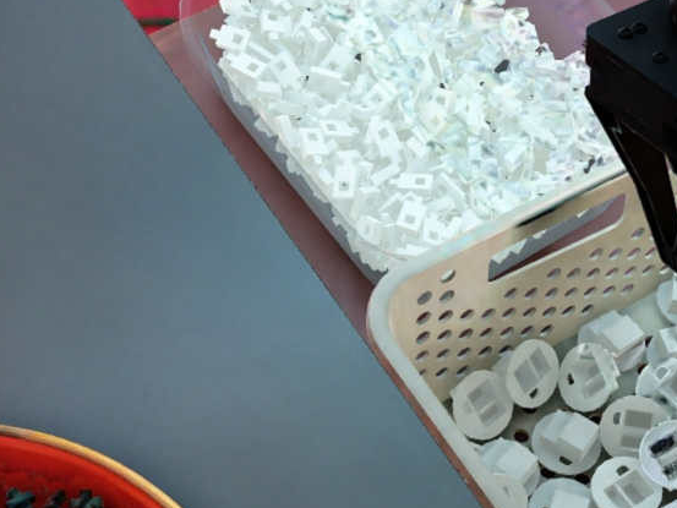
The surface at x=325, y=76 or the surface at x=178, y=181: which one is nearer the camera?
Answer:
the surface at x=178, y=181
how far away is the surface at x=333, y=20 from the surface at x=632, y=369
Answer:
23.6 cm
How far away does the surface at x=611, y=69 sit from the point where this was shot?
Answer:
73.7 cm
